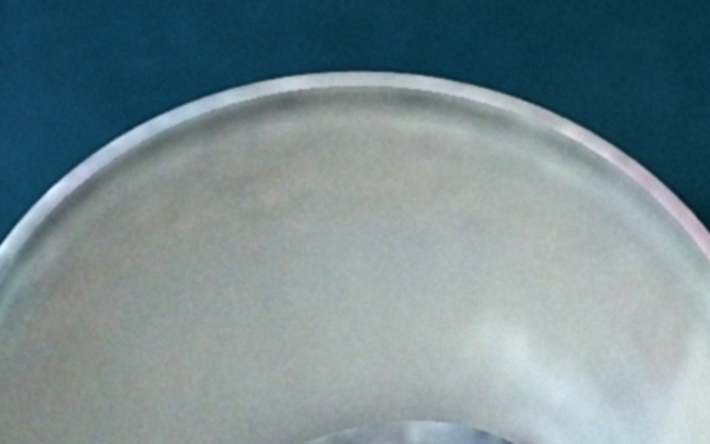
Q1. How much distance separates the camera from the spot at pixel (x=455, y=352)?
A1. 81.8 cm

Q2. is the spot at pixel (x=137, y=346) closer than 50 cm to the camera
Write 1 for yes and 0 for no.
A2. 0

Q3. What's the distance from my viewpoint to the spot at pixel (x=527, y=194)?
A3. 79.9 cm

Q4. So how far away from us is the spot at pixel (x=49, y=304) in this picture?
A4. 78.6 cm

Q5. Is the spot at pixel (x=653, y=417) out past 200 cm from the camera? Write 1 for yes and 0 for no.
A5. 0

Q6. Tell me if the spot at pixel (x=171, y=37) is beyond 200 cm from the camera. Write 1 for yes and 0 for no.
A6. 0

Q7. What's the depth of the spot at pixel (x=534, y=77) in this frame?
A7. 86.0 cm

